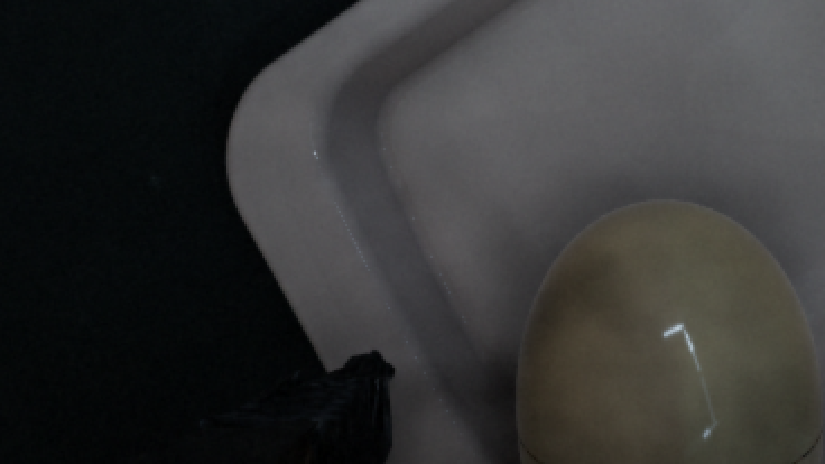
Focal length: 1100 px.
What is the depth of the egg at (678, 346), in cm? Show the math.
Physical span ~ 3.9 cm
Opposite edges: (520, 346), (815, 346)
Span in the image = 815 - 520 = 295 px
Distance = focal length * physical span / span in the image = 1100 * 3.9 / 295 = 14.5 cm
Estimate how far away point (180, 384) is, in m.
0.183
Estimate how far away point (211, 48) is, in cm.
17.0
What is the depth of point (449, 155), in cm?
17.0
